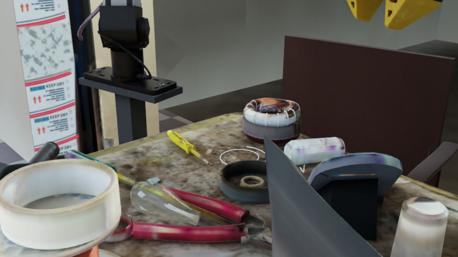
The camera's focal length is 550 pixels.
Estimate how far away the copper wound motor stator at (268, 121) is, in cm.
79.2
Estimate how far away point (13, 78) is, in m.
2.523
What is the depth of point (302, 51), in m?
1.375
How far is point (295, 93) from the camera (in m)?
1.430
